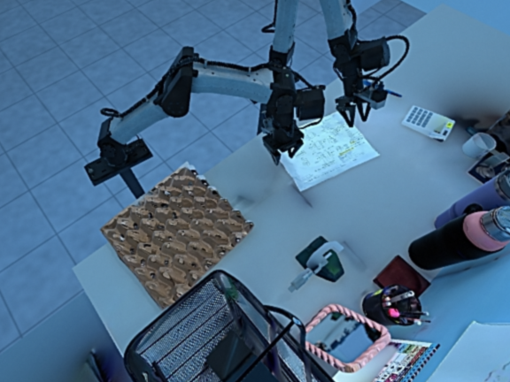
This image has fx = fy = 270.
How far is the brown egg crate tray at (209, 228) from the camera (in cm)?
75.0
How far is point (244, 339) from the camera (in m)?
0.54
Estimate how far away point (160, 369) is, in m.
0.52
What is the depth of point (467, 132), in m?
0.92
